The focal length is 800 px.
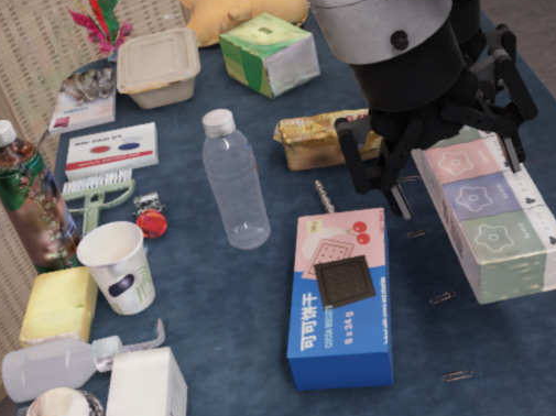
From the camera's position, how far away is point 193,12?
137.3cm

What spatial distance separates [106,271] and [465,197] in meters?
0.385

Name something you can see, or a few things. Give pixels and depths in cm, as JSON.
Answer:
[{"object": "tea bottle", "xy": [29, 216], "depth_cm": 90.6}, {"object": "green tissue pack", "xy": [285, 65], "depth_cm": 119.4}, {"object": "beige lidded food box", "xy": [161, 98], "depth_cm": 124.7}, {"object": "white paper cup", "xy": [122, 270], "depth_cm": 85.0}]

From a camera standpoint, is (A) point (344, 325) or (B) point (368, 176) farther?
(A) point (344, 325)

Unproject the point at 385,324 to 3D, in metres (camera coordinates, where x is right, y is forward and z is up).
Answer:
(0.101, 0.747, -0.109)

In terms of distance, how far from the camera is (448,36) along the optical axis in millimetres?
545

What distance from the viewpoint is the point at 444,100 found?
1.918 ft

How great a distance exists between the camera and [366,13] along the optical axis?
505 mm

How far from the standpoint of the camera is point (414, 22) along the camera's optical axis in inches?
20.17

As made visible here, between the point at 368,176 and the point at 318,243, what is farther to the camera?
the point at 318,243

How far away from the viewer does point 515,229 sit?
0.657 metres

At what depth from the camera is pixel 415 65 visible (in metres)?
0.536

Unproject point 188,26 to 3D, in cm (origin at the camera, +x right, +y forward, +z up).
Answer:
(-15.3, 137.5, 31.1)

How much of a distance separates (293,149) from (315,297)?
0.295 m

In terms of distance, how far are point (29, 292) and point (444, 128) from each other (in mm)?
1392

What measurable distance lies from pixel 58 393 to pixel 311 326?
0.252m

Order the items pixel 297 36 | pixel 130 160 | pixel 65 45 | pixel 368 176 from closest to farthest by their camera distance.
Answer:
pixel 368 176 → pixel 130 160 → pixel 297 36 → pixel 65 45

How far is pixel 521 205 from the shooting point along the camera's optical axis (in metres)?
0.679
